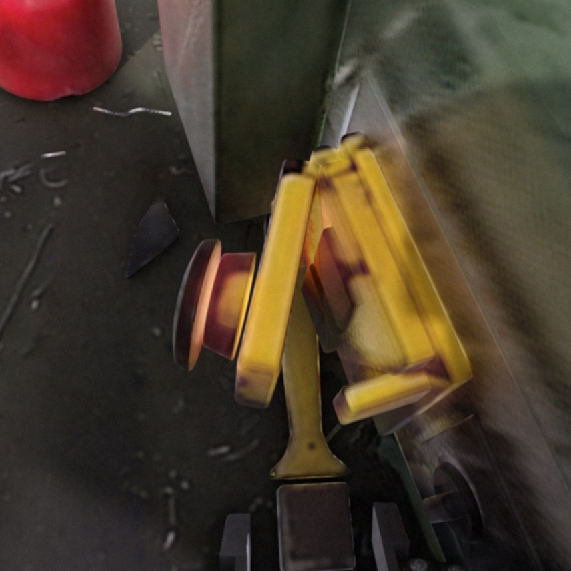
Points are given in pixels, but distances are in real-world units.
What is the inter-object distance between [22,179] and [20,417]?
4.10 inches

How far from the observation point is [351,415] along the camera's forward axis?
136 millimetres

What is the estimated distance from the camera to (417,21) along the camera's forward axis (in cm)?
12.1

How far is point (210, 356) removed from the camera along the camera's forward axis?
0.24m

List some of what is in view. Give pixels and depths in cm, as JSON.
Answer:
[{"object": "thin metal shard", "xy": [156, 233], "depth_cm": 25.4}]

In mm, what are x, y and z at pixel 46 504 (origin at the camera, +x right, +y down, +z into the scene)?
(-83, 76, 210)

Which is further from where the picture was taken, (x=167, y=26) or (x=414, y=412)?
(x=167, y=26)

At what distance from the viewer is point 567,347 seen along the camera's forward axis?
4.00 inches

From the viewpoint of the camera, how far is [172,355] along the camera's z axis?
0.774 feet

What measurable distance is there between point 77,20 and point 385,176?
16.8cm

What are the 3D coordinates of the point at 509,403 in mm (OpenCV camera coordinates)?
(45, 24, 122)

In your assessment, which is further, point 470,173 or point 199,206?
point 199,206

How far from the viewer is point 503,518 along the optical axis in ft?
0.44

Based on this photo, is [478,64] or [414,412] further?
[414,412]

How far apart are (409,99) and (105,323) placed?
0.15 meters

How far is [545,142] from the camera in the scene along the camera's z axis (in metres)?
0.10

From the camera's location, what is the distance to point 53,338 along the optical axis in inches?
9.21

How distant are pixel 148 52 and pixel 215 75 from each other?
0.16 meters
